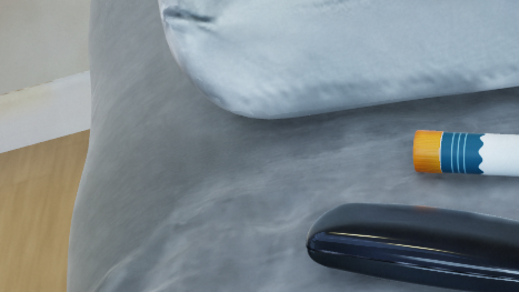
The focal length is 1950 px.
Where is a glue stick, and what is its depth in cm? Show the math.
Position in the image: (492, 152)
Edges: (473, 174), (475, 133)
Span in pixels = sqrt((475 - 473)^2 + (174 - 133)^2) = 41 px
Actual span: about 2.6 cm
Depth = focal length * actual span / span in pixels = 1950 * 2.6 / 41 = 123.7 cm
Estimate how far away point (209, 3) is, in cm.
131.0
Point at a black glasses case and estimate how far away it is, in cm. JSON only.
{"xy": [463, 264], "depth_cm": 113.7}
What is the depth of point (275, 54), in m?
1.32
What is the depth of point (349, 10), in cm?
131.2
